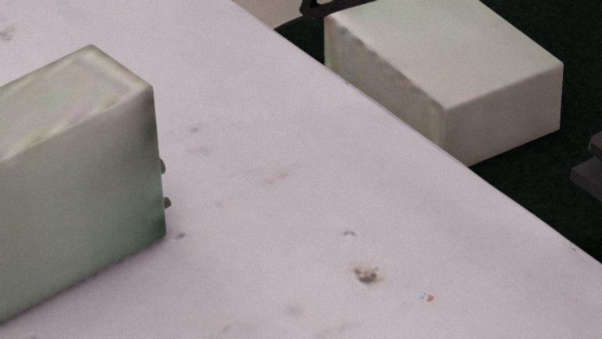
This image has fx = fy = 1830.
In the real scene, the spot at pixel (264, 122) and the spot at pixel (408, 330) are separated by 0.29 metres, point to point.
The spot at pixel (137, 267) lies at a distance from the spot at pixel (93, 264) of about 0.04 metres.
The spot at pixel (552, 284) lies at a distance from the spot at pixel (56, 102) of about 0.41 metres.
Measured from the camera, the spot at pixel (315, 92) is 1.63 metres away.
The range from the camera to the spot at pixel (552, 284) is 1.43 metres.
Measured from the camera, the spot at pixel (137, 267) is 1.43 metres away.
